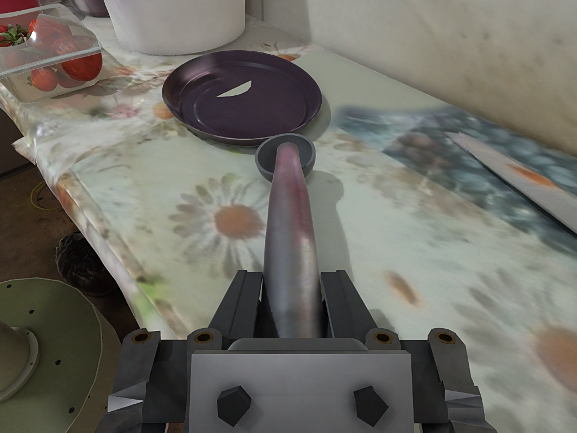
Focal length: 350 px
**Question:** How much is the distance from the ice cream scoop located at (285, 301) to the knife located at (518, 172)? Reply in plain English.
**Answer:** About 22.6 cm apart.

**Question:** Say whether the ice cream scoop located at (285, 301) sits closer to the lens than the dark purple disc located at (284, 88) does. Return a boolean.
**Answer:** True

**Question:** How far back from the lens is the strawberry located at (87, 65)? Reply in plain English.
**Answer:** It's about 34.0 cm away.

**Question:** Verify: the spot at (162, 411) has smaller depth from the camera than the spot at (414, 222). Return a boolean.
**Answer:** True

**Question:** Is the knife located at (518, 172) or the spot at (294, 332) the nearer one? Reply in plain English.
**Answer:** the spot at (294, 332)

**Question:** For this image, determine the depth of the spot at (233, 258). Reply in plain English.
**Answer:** I'd estimate 21.8 cm.

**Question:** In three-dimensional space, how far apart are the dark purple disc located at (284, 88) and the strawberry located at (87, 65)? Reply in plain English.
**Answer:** Somewhere around 19.4 cm.

